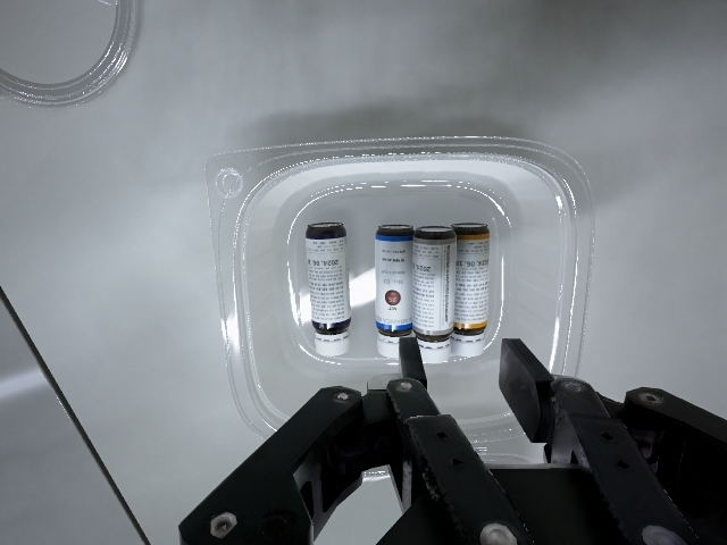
Left or right of the claw is the white bottle located at column 400, row 283?
left
L/R offset to the point at column 91, row 408 from the tips?
left by 0.237 m
Calculate the tool-frame translation, excluding approach, that aligns the gripper with the point at column 53, row 212.
left by 0.237 m; up by 0.047 m
How far away is the point at column 157, row 245 from the hand's fingertips?
0.203 m
